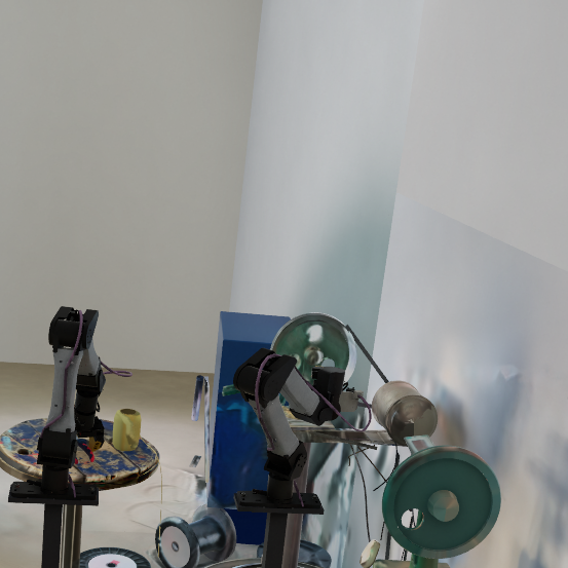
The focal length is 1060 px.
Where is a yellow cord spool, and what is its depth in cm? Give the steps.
Pixel: (128, 442)
Endpoints: (127, 408), (127, 450)
Span in pixels = 450 − 408 = 42 px
Real span ≈ 11.8 cm
Depth = focal length × real span ÷ span in pixels = 1060 × 11.8 ÷ 42 = 297.8 cm
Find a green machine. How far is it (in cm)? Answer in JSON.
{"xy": [458, 505], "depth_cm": 207.1}
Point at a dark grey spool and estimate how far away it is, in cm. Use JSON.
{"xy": [175, 533], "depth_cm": 392.8}
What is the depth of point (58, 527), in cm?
252.3
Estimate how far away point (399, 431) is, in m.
2.843
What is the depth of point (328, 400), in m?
2.601
